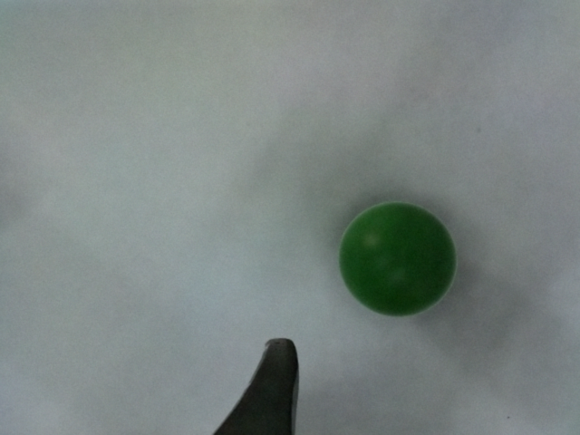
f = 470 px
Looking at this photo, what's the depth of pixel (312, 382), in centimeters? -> 20.7 centimeters.
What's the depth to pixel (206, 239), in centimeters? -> 20.3 centimeters.
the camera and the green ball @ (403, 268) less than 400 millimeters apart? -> Yes.
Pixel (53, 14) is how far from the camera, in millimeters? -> 197 millimeters.
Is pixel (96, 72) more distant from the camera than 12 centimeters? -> Yes.
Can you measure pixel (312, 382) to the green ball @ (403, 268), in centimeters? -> 7.8 centimeters.
